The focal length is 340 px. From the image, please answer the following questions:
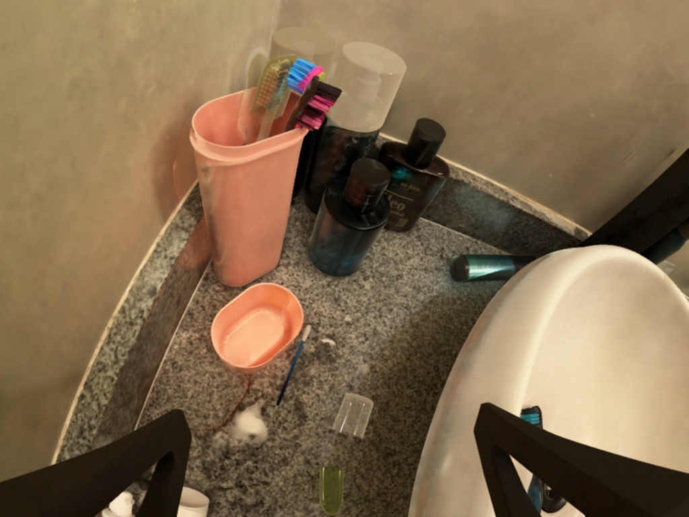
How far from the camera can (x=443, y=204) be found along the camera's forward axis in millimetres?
334

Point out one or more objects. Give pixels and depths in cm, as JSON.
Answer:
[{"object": "pink holder lid", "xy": [265, 329], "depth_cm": 25.9}, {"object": "capped toothbrush", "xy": [267, 103], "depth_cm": 16.1}, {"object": "dark blue bottle", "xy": [348, 244], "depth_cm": 25.3}]

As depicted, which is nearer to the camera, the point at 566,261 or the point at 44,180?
the point at 44,180

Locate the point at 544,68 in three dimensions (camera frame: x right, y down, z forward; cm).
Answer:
(15.6, -14.8, 20.5)

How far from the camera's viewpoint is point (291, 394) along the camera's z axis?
0.788ft

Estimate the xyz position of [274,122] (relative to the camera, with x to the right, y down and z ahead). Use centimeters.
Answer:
(-4.3, -8.4, 19.6)

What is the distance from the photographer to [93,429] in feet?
0.45

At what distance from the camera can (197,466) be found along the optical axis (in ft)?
0.64

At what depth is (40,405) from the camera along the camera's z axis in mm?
108

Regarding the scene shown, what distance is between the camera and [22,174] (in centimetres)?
7.6

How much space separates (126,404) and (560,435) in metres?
0.35

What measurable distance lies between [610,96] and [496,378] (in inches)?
9.84

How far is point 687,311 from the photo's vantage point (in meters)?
0.21

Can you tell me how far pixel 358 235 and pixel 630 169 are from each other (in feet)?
0.92

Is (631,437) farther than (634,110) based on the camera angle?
Yes

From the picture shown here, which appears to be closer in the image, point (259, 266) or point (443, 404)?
point (443, 404)

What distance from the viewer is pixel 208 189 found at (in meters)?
0.17

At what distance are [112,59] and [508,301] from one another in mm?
223
